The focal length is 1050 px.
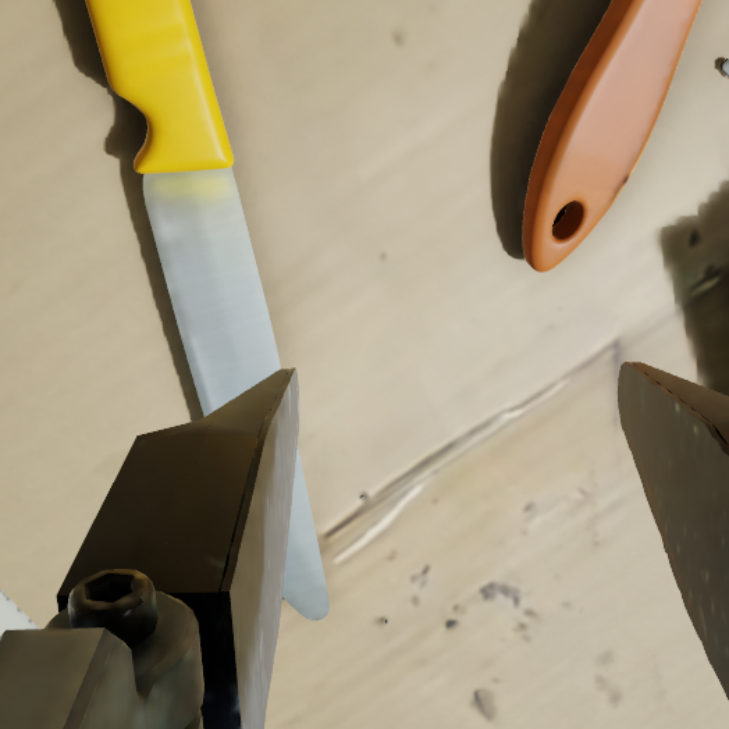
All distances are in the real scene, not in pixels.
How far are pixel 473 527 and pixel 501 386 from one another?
42 millimetres

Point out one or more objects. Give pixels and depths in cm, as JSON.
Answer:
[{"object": "orange handled paint brush", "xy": [611, 130], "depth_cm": 24.1}, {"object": "yellow handled knife", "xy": [174, 156], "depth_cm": 22.8}]

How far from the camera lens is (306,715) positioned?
0.991 feet

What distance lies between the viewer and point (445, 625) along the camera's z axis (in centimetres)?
30.0

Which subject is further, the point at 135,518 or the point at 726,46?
the point at 726,46

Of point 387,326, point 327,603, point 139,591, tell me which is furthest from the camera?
point 327,603

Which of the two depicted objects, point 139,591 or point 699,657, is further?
point 699,657

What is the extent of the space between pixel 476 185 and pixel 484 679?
0.147 metres

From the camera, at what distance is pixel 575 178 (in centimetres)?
24.5

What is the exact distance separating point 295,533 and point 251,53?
4.74 inches

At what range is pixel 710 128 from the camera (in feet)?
0.860

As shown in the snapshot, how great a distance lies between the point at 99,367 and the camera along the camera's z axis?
254mm

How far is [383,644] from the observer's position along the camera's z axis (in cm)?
29.9

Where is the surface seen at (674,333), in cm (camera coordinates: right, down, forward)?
(8.3, -0.8, 28.1)

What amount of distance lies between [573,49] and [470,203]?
4.4 centimetres

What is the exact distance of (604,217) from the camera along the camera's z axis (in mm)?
265

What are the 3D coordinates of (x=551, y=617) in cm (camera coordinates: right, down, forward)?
(5.4, 7.3, 30.7)

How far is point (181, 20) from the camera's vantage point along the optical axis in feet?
0.715
